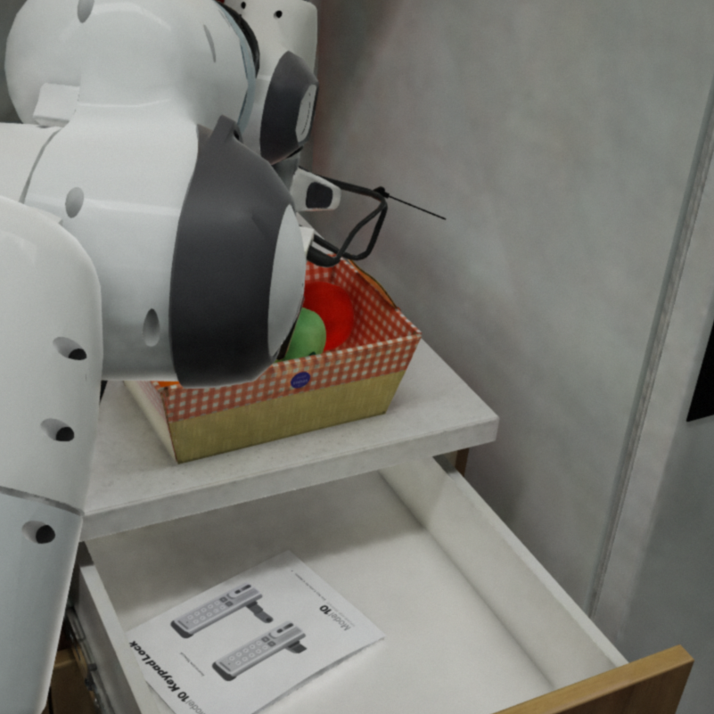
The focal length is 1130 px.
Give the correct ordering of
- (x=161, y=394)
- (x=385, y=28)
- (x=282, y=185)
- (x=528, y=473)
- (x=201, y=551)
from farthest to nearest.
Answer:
(x=385, y=28)
(x=528, y=473)
(x=201, y=551)
(x=161, y=394)
(x=282, y=185)

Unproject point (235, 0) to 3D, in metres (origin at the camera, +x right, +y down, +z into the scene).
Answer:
(-0.096, -0.283, 0.905)

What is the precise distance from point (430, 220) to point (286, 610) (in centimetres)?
48.9

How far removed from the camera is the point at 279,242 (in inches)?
18.81

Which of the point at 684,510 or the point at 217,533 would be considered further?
the point at 217,533

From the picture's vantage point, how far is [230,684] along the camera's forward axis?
1016 millimetres

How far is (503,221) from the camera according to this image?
119.5 cm

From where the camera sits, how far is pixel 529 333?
1.189m

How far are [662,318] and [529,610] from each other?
29.9 centimetres

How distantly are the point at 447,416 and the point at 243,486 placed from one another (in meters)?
0.226

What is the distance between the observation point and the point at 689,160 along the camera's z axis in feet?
3.075

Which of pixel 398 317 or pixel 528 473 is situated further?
pixel 528 473

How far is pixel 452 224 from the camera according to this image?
128.6 cm

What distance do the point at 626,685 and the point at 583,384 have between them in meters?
0.324

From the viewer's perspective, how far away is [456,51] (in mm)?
1213

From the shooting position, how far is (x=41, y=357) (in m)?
0.380

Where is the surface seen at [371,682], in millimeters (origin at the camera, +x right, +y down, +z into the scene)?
(13, 299, 1038)

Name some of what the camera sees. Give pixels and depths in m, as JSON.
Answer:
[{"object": "instruction booklet", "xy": [274, 648], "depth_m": 1.057}, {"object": "runners", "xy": [73, 619], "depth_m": 1.049}]
